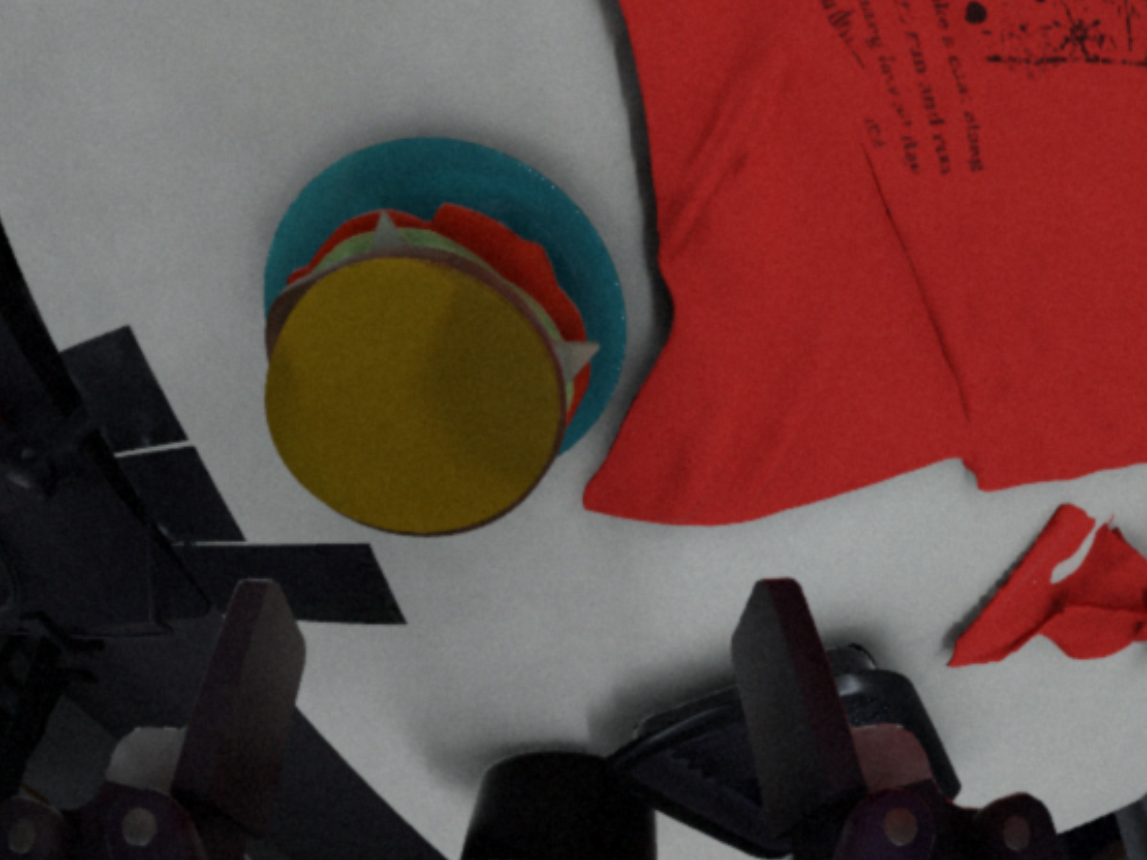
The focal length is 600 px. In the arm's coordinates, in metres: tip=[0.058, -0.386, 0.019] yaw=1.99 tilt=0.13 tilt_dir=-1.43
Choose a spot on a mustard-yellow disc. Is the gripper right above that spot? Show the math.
Mustard-yellow disc: pixel (368, 352)
Going straight down, the gripper lands at: (539, 460)
Offset right in the picture: about -0.033 m
Offset up in the picture: about 0.028 m
Picture right, in the arm's axes = (cos(yaw), sin(yaw)) = (cos(1.99), sin(1.99)) = (-0.407, 0.913)
Picture up, in the arm's axes = (-sin(yaw), cos(yaw)) = (-0.913, -0.407)
Move = offset right * picture right + offset up * picture up = -0.033 * (-0.407, 0.913) + 0.028 * (-0.913, -0.407) = (-0.012, -0.042) m
New position = tip + move = (0.058, -0.386) + (-0.012, -0.042) = (0.046, -0.428) m
Distance to move = sqrt((-0.012)^2 + (-0.042)^2) = 0.044 m
Lined up (within 0.02 m)? 0.044 >= 0.02, so no
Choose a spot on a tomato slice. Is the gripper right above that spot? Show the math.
Tomato slice: pixel (478, 230)
Going straight down, the gripper lands at: (539, 460)
Offset right in the picture: about -0.016 m
Offset up in the picture: about 0.043 m
Picture right, in the arm's axes = (cos(yaw), sin(yaw)) = (cos(1.99), sin(1.99)) = (-0.407, 0.913)
Picture up, in the arm's axes = (-sin(yaw), cos(yaw)) = (-0.913, -0.407)
Move = offset right * picture right + offset up * picture up = -0.016 * (-0.407, 0.913) + 0.043 * (-0.913, -0.407) = (-0.033, -0.032) m
New position = tip + move = (0.058, -0.386) + (-0.033, -0.032) = (0.025, -0.418) m
Distance to move = sqrt((-0.033)^2 + (-0.032)^2) = 0.046 m
Lined up (within 0.02 m)? 0.046 >= 0.02, so no
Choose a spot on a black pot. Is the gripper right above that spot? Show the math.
Black pot: pixel (542, 821)
Going straight down, the gripper lands at: (539, 460)
Offset right in the picture: about 0.008 m
Offset up in the picture: about -0.225 m
Picture right, in the arm's axes = (cos(yaw), sin(yaw)) = (cos(1.99), sin(1.99)) = (-0.407, 0.913)
Picture up, in the arm's axes = (-sin(yaw), cos(yaw)) = (-0.913, -0.407)
Move = offset right * picture right + offset up * picture up = 0.008 * (-0.407, 0.913) + (-0.225) * (-0.913, -0.407) = (0.202, 0.099) m
New position = tip + move = (0.058, -0.386) + (0.202, 0.099) = (0.260, -0.287) m
Distance to move = sqrt(0.202^2 + 0.099^2) = 0.225 m
Lined up (within 0.02 m)? 0.225 >= 0.02, so no
